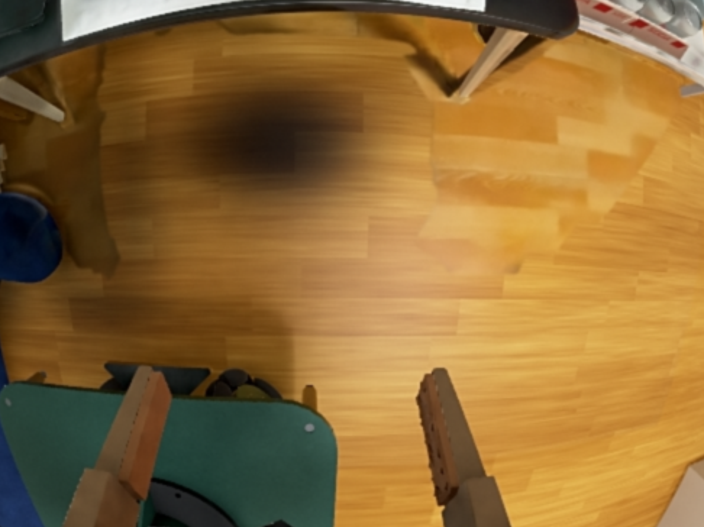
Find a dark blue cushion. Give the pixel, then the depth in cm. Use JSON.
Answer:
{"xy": [19, 248], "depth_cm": 49.1}

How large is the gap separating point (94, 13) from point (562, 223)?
0.76 meters

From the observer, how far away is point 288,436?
0.42 meters

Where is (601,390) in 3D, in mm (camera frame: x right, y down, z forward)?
(584, 272, 752)

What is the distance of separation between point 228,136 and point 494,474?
86.5 cm

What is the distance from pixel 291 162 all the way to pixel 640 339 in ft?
2.79

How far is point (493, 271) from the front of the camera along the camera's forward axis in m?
0.67

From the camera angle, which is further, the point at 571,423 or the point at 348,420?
the point at 571,423

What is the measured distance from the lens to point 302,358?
0.66 meters

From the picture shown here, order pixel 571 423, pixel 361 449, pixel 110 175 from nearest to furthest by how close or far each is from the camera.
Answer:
pixel 110 175 < pixel 361 449 < pixel 571 423

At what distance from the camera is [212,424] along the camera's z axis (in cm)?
40.6

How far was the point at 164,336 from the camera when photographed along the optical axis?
629 millimetres

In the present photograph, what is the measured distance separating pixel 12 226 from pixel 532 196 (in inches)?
35.57

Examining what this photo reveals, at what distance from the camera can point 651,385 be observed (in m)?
0.77

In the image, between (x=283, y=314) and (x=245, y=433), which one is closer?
(x=245, y=433)

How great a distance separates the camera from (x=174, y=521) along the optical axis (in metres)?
0.41

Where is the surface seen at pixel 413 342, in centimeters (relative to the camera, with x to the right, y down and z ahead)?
(11.0, 13.7, 67.8)

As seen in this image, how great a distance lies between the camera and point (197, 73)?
565 mm

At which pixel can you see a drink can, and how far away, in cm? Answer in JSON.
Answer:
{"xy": [649, 10], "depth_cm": 42.1}
